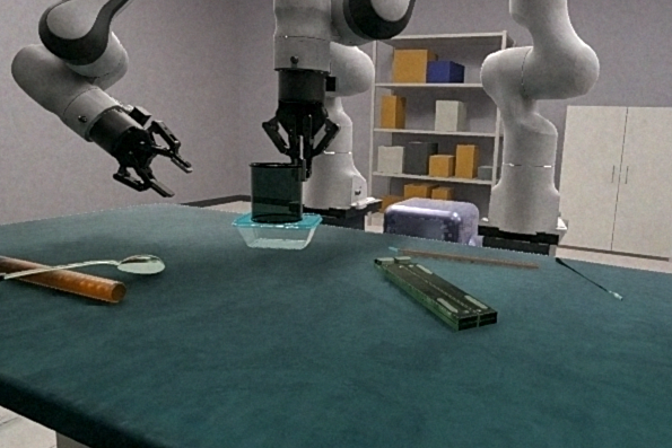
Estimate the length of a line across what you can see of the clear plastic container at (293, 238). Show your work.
Physical size ≈ 11.9 cm
Edge pixels: (244, 240), (312, 234)
Apparent size = √((312 - 244)² + (240 - 234)²) = 68 px
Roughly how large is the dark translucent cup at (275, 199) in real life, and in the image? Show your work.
Physical size ≈ 9.8 cm
Edge pixels: (275, 162), (275, 224)
Apparent size = 224 - 162 = 62 px
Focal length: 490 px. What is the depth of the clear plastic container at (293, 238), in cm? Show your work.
Depth = focal length × physical size / apparent size = 490 × 11.9 / 68 = 85.8 cm
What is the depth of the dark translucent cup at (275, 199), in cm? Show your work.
Depth = focal length × physical size / apparent size = 490 × 9.8 / 62 = 77.5 cm
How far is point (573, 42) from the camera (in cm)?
95.0
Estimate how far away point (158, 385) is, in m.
0.412
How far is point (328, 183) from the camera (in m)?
1.227
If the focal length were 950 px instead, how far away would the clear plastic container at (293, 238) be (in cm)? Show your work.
Depth = focal length × physical size / apparent size = 950 × 11.9 / 68 = 166.2 cm
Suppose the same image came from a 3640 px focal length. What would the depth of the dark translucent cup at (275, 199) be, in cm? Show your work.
Depth = focal length × physical size / apparent size = 3640 × 9.8 / 62 = 575.4 cm
